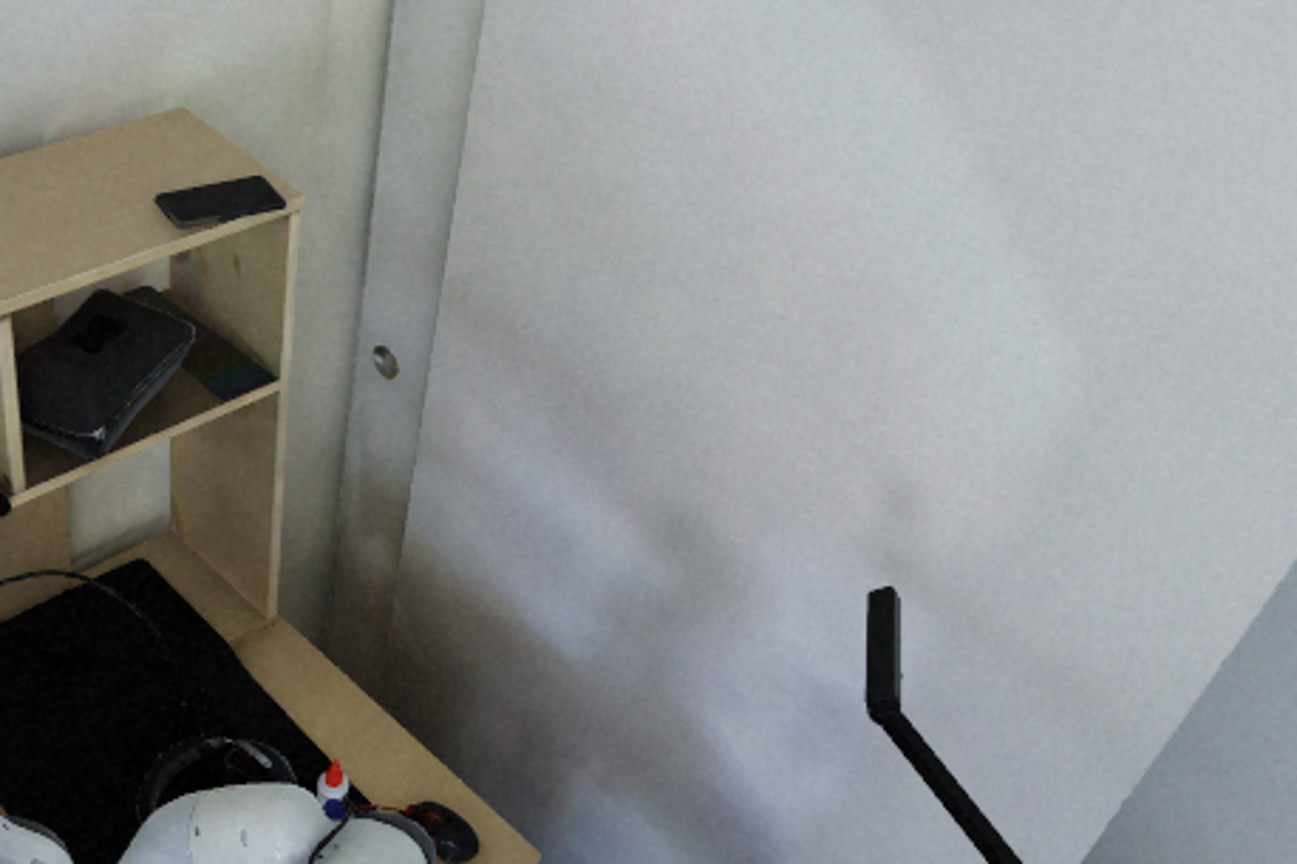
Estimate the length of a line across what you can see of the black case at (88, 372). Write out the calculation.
Real size ~ 21.5 cm
Edges: (34, 435), (146, 306)
Size in the image = sqrt((146 - 34)**2 + (435 - 306)**2) = 171 px
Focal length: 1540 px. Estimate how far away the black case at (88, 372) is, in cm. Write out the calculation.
Depth = focal length * real size / size in the image = 1540 * 21.5 / 171 = 193.6 cm
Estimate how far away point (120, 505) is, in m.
2.440
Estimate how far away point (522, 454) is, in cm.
238.2
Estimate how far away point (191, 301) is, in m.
2.157
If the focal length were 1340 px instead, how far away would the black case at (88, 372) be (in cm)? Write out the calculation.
Depth = focal length * real size / size in the image = 1340 * 21.5 / 171 = 168.5 cm
